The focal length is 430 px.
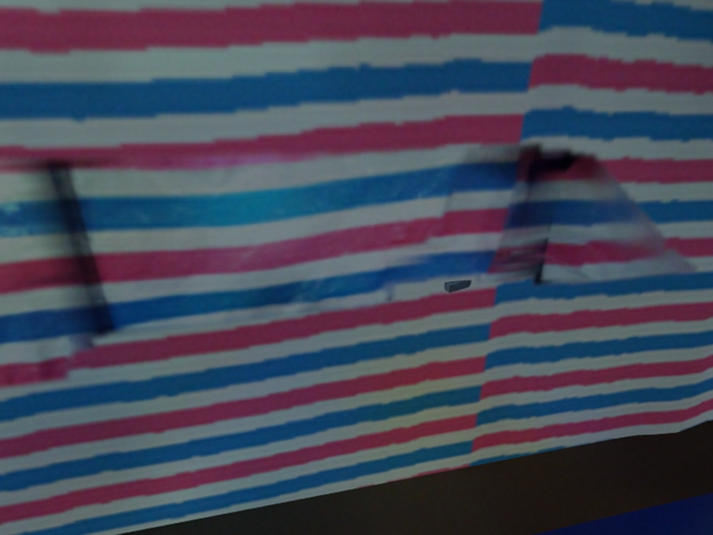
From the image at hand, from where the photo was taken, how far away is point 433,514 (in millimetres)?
1419

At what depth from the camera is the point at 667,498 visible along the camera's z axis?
1.47m

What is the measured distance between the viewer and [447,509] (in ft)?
4.70

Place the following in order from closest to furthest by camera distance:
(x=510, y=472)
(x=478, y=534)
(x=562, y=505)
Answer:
(x=478, y=534), (x=562, y=505), (x=510, y=472)

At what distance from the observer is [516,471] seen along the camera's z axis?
1.57 metres

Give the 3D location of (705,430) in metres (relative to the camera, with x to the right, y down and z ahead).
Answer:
(1.415, 0.661, 1.747)

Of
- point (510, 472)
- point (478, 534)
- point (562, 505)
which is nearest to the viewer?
point (478, 534)

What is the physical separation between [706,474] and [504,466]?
0.72 m

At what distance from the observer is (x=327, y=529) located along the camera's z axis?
1370mm

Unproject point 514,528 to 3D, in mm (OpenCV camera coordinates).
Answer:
(505, 833, 1373)

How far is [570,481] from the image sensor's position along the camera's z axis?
153.1 centimetres

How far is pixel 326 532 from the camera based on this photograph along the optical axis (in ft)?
4.47

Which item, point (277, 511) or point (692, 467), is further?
point (692, 467)

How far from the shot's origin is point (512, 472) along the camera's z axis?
61.65 inches

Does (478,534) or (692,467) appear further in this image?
(692,467)

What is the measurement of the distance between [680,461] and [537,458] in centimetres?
53.0

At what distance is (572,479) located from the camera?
5.045ft

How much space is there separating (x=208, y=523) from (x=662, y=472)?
1.60 m

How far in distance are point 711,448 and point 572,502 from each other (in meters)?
0.68

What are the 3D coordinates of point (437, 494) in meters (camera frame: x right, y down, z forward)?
(0.280, 0.782, 1.484)

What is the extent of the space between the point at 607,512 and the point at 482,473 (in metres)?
0.40

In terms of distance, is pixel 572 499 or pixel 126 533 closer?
pixel 126 533

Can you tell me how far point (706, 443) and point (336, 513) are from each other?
4.817 ft
